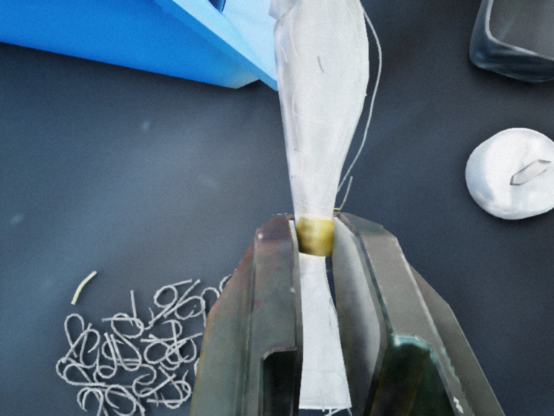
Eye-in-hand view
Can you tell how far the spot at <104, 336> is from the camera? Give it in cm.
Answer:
16 cm
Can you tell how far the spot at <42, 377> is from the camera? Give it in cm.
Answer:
16 cm
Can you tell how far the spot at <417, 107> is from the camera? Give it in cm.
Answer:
18 cm
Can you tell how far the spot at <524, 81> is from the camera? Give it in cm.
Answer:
18 cm
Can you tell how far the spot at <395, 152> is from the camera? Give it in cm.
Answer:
17 cm
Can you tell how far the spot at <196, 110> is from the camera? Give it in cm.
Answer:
18 cm
